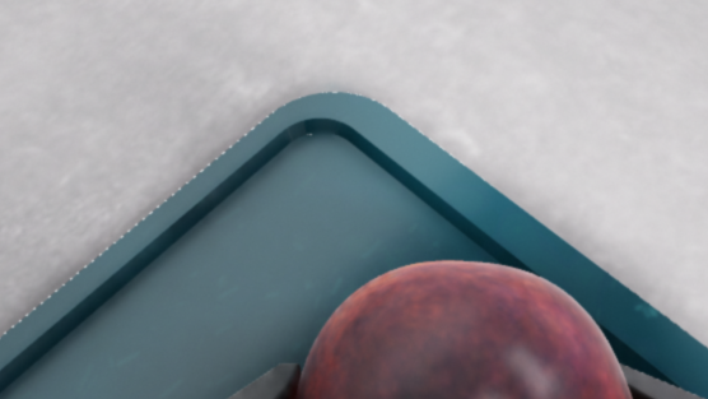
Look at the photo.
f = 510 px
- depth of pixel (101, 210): 16.6 cm
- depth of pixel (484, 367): 6.4 cm
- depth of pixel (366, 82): 18.3 cm
